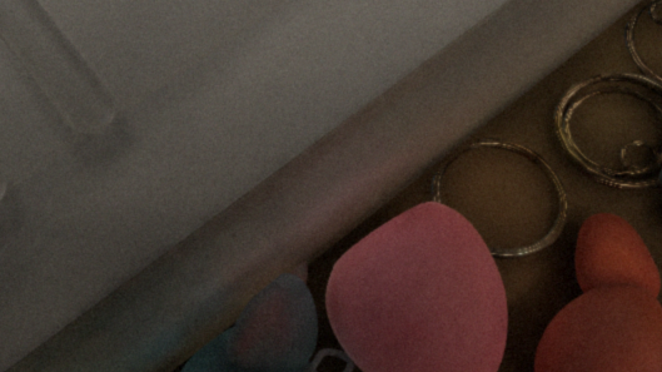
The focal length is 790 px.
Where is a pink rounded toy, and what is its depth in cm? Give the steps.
Position in the image: (426, 340)
Endpoints: (353, 360), (496, 265)
Span in pixels = sqrt((496 - 353)^2 + (360 - 265)^2) = 172 px
Physical span: about 3.7 cm
Distance = focal length * physical span / span in pixels = 790 * 3.7 / 172 = 17.0 cm
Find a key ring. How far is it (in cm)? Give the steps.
Position in the image: (605, 174)
Endpoints: (576, 82), (659, 165)
Span in pixels = sqrt((659 - 576)^2 + (165 - 82)^2) = 117 px
Physical span: about 3.0 cm
Distance = focal length * physical span / span in pixels = 790 * 3.0 / 117 = 20.3 cm
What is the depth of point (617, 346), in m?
0.158
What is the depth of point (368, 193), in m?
0.191
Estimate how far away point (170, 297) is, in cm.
14.2
